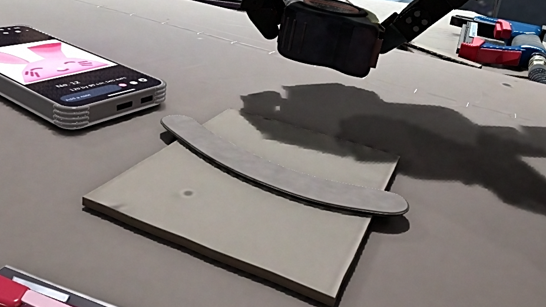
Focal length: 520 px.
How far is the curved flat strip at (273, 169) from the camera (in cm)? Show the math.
Real span ≈ 12.8 cm
Edge pixels: (166, 130), (399, 216)
Span in the image = √((399 − 166)² + (216 − 130)²) = 248 px
Distance = focal length × real span ÷ span in the image = 520 × 12.8 ÷ 248 = 26.8 cm
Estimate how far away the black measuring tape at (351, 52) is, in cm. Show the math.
Real span ≈ 6.6 cm
Edge pixels: (281, 21), (381, 47)
Span in the image = √((381 − 281)² + (47 − 21)²) = 103 px
Distance = focal length × real span ÷ span in the image = 520 × 6.6 ÷ 103 = 33.3 cm
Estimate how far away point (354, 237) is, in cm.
21.6
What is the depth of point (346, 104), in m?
0.383
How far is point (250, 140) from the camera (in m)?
0.289
